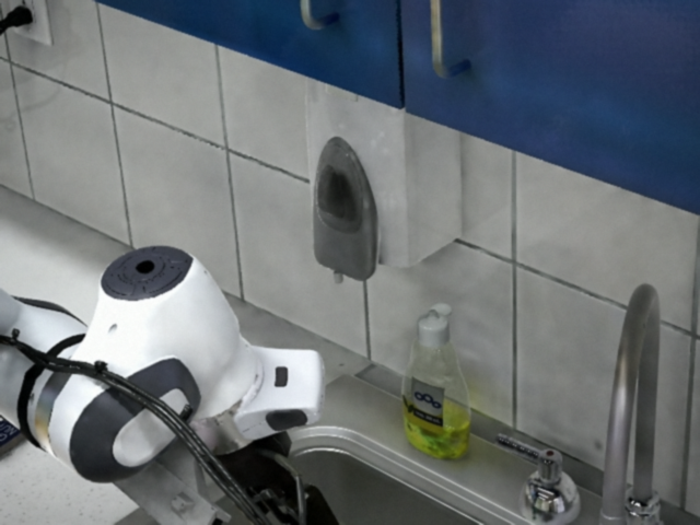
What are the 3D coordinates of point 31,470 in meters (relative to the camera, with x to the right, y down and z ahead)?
(-0.327, 0.214, 1.658)

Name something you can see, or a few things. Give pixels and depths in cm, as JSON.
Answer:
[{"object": "dish soap bottle", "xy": [445, 387], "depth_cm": 157.9}, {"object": "dispenser lever", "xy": [348, 242], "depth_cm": 154.7}, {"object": "faucet spout", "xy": [636, 346], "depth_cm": 121.4}, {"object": "faucet handle", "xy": [550, 461], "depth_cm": 151.5}]

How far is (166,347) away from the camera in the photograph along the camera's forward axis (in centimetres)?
120.6

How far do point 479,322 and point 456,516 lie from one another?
0.653 ft

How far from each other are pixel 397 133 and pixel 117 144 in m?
0.581

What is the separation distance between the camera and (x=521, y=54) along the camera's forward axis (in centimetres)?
93.9

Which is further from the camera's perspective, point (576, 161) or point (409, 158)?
point (409, 158)

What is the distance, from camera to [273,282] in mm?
1852

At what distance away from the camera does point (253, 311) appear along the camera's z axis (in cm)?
189.6

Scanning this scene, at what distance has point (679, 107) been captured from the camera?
0.876m

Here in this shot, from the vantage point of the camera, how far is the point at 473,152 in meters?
1.540

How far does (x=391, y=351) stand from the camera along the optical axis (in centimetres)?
175.6

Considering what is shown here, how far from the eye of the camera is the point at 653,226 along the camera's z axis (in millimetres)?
1422

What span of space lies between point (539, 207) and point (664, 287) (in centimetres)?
14.3

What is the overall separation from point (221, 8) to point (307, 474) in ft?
2.271

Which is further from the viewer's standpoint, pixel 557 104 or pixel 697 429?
pixel 697 429

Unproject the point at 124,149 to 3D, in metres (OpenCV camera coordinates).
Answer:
(-0.273, -0.137, 1.953)

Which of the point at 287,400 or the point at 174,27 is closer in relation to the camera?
the point at 174,27
